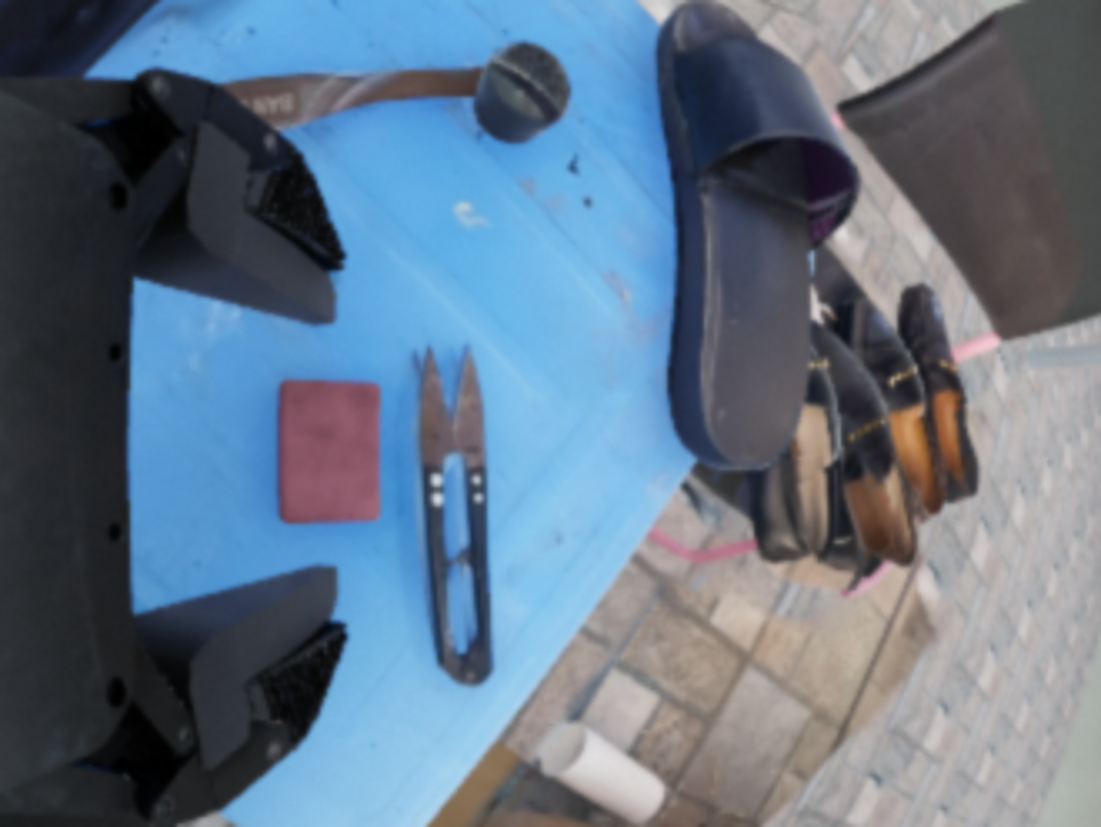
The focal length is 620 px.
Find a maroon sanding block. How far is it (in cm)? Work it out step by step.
Pixel: (325, 481)
Edge pixels: (328, 380), (328, 523)
Size in the image = 523 - 380 = 143 px
Real size: about 5.2 cm
Depth = focal length * real size / size in the image = 620 * 5.2 / 143 = 22.5 cm
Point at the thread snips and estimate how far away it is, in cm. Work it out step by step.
Pixel: (452, 441)
Edge pixels: (447, 397), (460, 686)
Size in the image = sqrt((460 - 447)^2 + (686 - 397)^2) = 289 px
Real size: about 12.0 cm
Depth = focal length * real size / size in the image = 620 * 12.0 / 289 = 25.7 cm
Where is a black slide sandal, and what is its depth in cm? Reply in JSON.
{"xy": [805, 181], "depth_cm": 33.3}
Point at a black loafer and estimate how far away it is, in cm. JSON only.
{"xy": [922, 341], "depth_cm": 67.6}
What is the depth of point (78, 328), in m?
0.06
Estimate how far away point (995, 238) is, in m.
0.57
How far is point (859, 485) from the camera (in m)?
0.57
